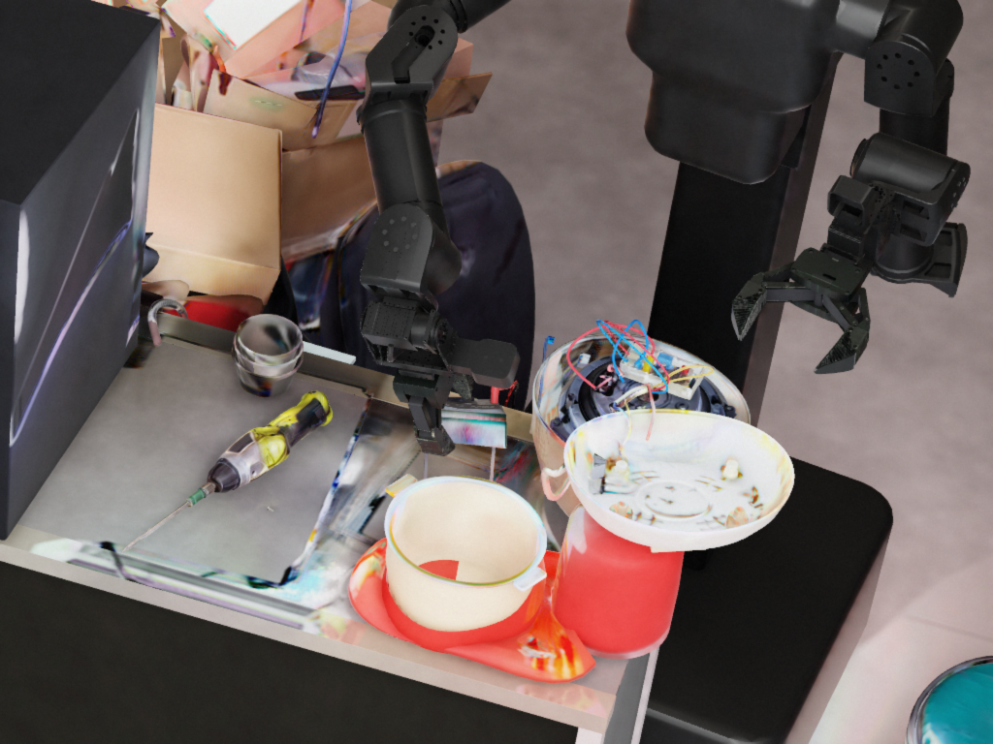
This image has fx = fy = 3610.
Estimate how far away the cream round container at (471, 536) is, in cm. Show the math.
Actual size ~ 18.8 cm
Edges: (385, 553), (544, 553)
Size in pixels = 544 - 385 = 159 px
Depth = focal length * actual size / size in pixels = 3610 * 18.8 / 159 = 426.8 cm
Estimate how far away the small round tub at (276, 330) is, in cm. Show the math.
Actual size ~ 8.1 cm
Edges: (237, 339), (301, 339)
Size in pixels = 301 - 237 = 64 px
Depth = focal length * actual size / size in pixels = 3610 * 8.1 / 64 = 456.9 cm
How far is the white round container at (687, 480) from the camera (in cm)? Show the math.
Actual size ~ 26.4 cm
Edges: (570, 480), (794, 480)
Size in pixels = 794 - 570 = 224 px
Depth = focal length * actual size / size in pixels = 3610 * 26.4 / 224 = 425.5 cm
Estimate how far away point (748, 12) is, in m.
4.346
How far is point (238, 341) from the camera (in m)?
4.588
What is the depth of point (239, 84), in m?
4.991
